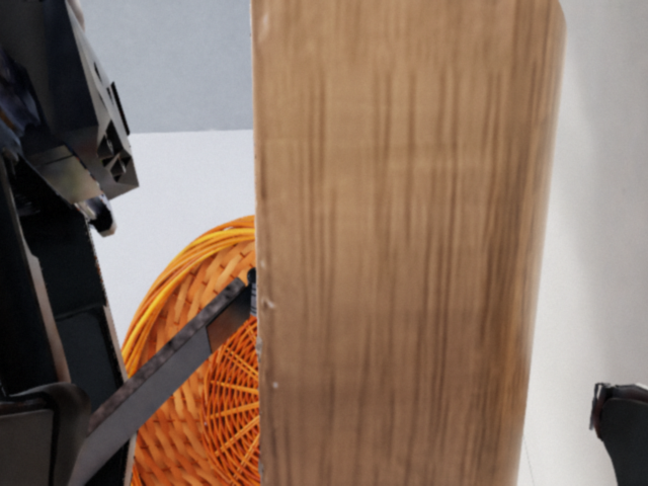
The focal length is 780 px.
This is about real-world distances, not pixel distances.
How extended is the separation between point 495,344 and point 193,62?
83.6cm

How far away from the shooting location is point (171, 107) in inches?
34.73

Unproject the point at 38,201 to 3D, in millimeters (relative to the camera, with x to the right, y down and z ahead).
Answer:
(-62, -9, 168)

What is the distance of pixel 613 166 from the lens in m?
0.228

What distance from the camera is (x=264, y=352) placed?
0.069 metres

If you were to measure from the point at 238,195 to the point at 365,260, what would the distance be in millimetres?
793

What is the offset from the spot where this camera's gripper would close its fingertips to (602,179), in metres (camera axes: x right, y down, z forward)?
(0.082, -0.039, 0.141)

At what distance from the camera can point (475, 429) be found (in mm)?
74

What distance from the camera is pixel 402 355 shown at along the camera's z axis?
0.070 m

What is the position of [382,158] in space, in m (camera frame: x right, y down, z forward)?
(0.005, -0.007, 0.064)

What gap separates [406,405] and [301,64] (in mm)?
32

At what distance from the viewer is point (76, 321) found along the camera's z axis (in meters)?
0.166

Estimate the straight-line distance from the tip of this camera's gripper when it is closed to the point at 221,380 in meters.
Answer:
0.643

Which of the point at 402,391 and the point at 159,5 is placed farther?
the point at 159,5

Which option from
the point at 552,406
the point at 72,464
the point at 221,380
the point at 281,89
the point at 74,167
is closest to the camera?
the point at 281,89

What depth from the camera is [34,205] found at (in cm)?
16.9

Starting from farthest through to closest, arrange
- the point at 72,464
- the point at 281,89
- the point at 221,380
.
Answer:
the point at 221,380
the point at 72,464
the point at 281,89

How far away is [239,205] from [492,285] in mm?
786

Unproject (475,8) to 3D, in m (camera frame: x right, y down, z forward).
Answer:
(0.012, -0.018, 0.060)

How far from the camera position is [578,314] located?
0.257 meters

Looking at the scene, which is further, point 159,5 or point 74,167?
point 159,5

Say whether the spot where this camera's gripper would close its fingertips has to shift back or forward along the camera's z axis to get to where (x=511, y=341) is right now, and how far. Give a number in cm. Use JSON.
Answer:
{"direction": "back", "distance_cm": 2.2}

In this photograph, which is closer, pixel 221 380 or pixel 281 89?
pixel 281 89

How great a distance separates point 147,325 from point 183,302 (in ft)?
0.129

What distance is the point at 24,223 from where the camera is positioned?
6.76 inches

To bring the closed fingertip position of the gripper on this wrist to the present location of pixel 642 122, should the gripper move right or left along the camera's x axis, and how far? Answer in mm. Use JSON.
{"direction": "right", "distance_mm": 84}

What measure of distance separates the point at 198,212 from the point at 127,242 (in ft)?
0.271
